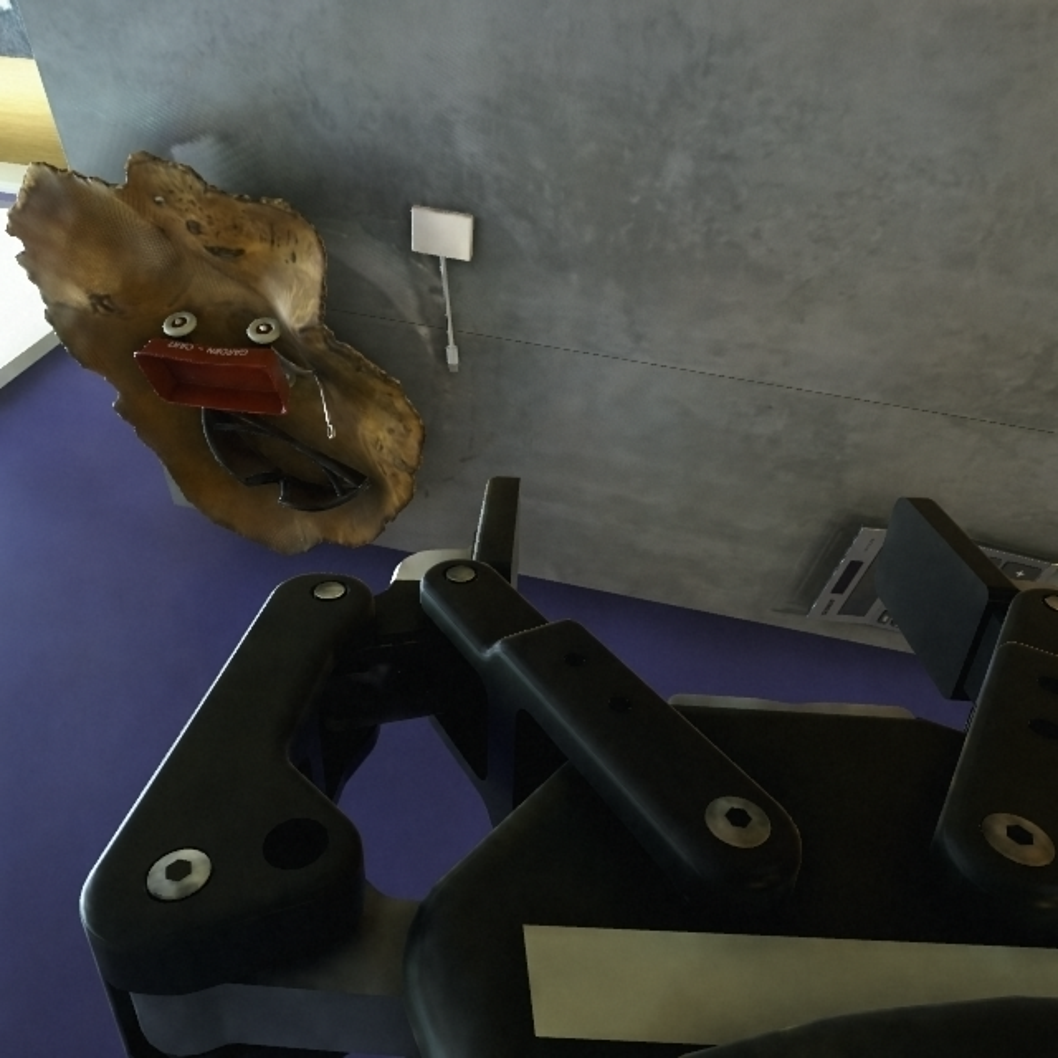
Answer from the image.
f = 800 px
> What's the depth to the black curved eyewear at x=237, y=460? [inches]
Estimated at 23.9 in.
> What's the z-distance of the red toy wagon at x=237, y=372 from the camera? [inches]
About 21.7 in.
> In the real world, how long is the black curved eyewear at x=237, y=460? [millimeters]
I'd put the black curved eyewear at x=237, y=460 at 122 mm.
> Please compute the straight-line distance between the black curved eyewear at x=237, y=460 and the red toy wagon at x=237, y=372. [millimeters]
Somewhere around 80 mm.
